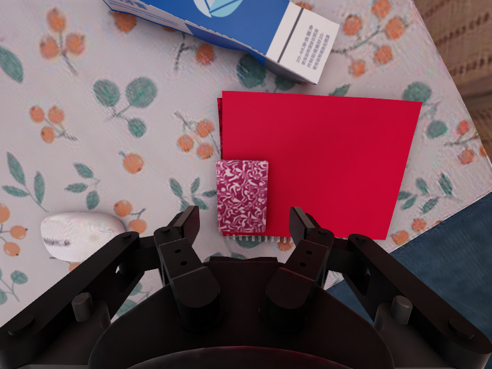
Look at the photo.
How close are the fingertips to the playing card at (238, 208), distance-wise? Around 0.067 m to the playing card at (238, 208).
To aim at point (25, 85), where should the TCP go, across and up or down? I'd say 0.250 m to the left and 0.117 m up.
Robot self-check: advance 0.06 m in gripper direction; still short of point (25, 85)? True or false? True.
